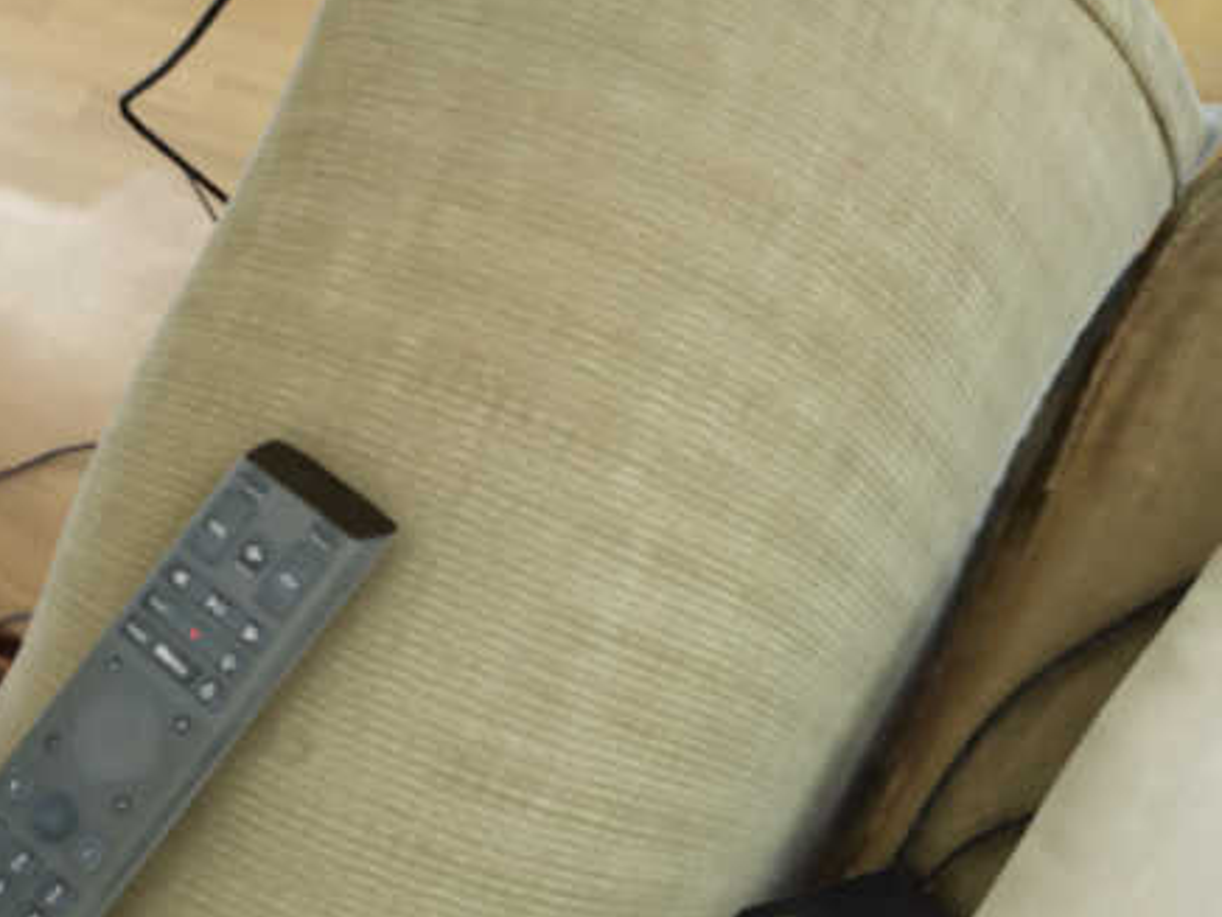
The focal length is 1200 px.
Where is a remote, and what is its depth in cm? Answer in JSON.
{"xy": [273, 542], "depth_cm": 31.4}
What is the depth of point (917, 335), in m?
0.37
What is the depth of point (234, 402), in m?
0.35
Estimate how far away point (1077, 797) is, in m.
0.39
